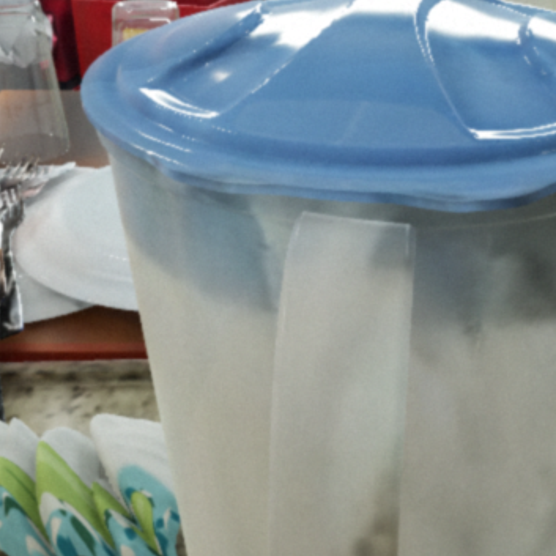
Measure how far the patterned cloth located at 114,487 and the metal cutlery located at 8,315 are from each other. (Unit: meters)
Just about 0.191 m.
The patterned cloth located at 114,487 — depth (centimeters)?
42.7 cm from the camera.
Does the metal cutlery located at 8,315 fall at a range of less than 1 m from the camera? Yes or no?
Yes.
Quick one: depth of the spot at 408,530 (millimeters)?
Approximately 237 mm.
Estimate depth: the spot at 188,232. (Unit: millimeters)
210 mm from the camera.
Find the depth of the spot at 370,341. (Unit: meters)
The spot at 370,341 sits about 0.167 m away.
